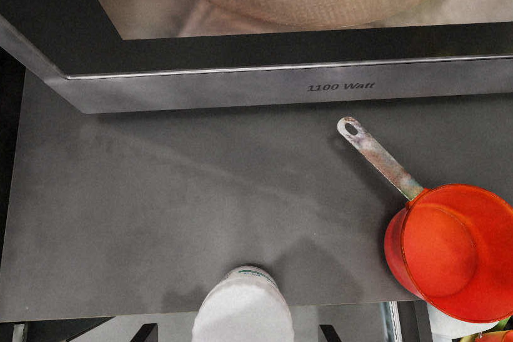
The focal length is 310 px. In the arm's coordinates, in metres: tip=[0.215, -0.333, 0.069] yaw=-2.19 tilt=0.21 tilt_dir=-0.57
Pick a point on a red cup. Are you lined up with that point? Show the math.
Red cup: pixel (461, 271)
Where the gripper would land: (239, 333)
Error right in the image ≈ 0.178 m
Error up in the image ≈ 0.022 m
Image right, in the arm's axes = (cos(yaw), sin(yaw)) = (cos(-2.19), sin(-2.19)) = (-0.580, -0.814)
Image up, in the arm's axes = (-sin(yaw), cos(yaw)) = (0.814, -0.580)
Move = error right * image right + error up * image up = 0.178 * (-0.580, -0.814) + 0.022 * (0.814, -0.580) = (-0.085, -0.158) m
Goal = tip + move = (0.215, -0.333) + (-0.085, -0.158) = (0.130, -0.491) m
Distance to move = sqrt((-0.085)^2 + (-0.158)^2) = 0.179 m
Lined up (within 0.02 m)? 0.179 >= 0.02, so no
